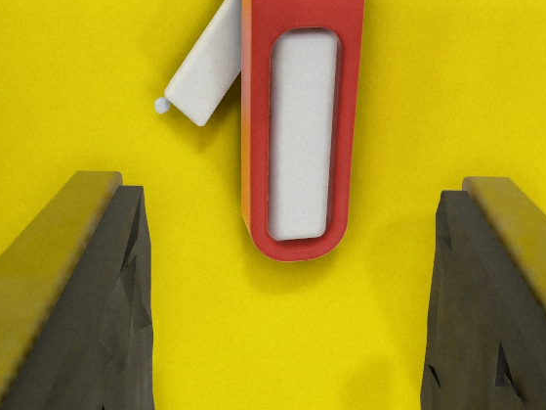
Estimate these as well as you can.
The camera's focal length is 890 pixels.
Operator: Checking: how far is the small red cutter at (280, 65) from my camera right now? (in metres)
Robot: 0.095 meters
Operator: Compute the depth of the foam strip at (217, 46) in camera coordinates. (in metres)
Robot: 0.101 meters
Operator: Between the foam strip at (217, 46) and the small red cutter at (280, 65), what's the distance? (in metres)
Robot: 0.009 meters
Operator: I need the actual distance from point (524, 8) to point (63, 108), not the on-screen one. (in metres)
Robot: 0.056 meters
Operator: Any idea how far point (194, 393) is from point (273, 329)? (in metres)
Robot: 0.015 meters
